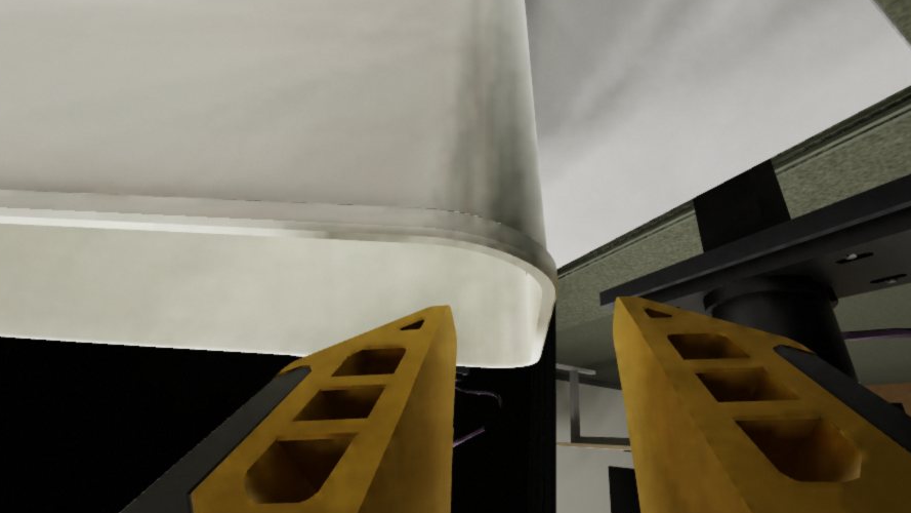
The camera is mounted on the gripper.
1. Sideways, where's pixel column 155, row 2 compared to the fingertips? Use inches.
The side-to-side move that centers the gripper on pixel column 155, row 2 is 3.4 in to the left.
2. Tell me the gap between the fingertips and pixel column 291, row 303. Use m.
The straight-line distance between the gripper tips and pixel column 291, row 303 is 0.098 m.
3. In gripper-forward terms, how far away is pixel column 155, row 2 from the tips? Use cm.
The axial distance from the jaws to pixel column 155, row 2 is 3.0 cm.
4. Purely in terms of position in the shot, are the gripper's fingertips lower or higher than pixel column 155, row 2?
In the shot, the gripper's fingertips appear lower than pixel column 155, row 2.
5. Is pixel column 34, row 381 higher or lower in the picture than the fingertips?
In the picture, pixel column 34, row 381 appears lower than the fingertips.
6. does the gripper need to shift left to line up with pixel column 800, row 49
Nope.
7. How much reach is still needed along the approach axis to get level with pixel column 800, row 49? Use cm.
In the gripper's forward direction, the gap from the tips to pixel column 800, row 49 measures 6.5 cm.
